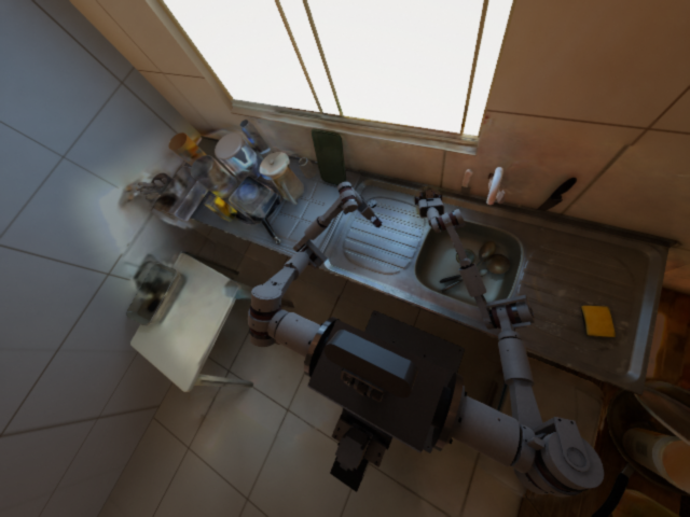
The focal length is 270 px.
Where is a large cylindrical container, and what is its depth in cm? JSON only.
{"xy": [235, 143], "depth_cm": 142.4}
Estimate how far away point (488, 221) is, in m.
1.150
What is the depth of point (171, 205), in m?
1.637
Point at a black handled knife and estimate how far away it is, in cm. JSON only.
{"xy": [546, 206], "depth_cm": 103.5}
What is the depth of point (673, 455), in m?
0.993
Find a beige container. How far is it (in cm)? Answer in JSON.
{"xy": [285, 182], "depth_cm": 133.4}
